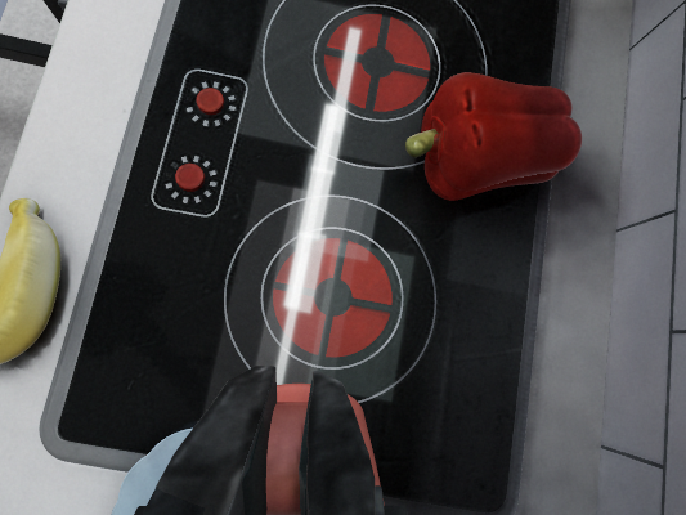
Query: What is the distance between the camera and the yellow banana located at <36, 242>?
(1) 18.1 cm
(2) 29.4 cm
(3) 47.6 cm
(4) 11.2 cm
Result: (1) 18.1 cm
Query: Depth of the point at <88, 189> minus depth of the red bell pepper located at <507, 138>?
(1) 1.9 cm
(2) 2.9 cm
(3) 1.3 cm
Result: (2) 2.9 cm
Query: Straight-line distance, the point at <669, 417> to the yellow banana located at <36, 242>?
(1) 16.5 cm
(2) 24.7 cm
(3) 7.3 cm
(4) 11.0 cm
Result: (2) 24.7 cm
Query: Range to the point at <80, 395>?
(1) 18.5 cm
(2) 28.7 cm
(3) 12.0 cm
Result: (1) 18.5 cm
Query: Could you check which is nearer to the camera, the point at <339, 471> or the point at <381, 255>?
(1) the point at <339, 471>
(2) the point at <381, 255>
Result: (1) the point at <339, 471>
